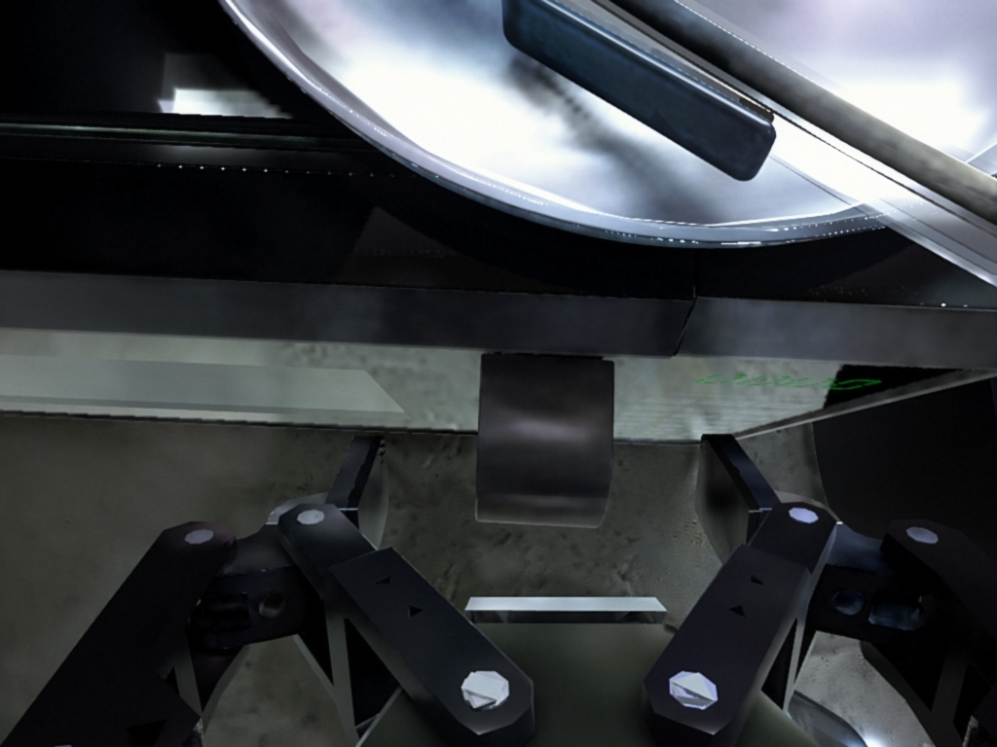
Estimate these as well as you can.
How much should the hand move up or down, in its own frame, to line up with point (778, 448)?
Down: 3.9 inches.
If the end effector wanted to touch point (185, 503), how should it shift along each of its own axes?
Left: 7.5 inches, then down: 4.8 inches, then forward: 7.1 inches.
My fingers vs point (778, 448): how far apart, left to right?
Right: 6.0 inches.
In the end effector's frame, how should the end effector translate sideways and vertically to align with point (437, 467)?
Left: 1.8 inches, then down: 4.2 inches.
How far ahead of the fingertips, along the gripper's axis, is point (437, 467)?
7.6 inches.
